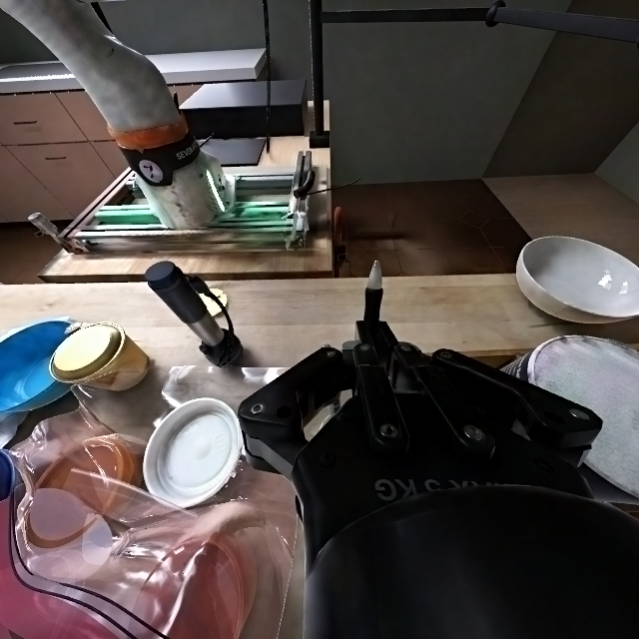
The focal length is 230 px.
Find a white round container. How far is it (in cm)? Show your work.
Location: (195, 426)
Endpoints: (154, 431), (232, 470)
Apparent size = sqrt((232 - 154)^2 + (470 - 431)^2) = 87 px
Physical size ≈ 9.3 cm
Distance from the camera = focal length * physical size / apparent size = 230 * 9.3 / 87 = 24.6 cm
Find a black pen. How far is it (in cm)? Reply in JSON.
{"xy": [374, 279], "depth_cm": 14.6}
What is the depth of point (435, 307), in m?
0.34
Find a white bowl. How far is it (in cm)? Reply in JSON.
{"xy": [567, 283], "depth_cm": 34.8}
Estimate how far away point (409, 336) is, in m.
0.32
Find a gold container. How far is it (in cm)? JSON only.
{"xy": [109, 351], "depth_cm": 24.5}
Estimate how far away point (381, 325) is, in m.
0.16
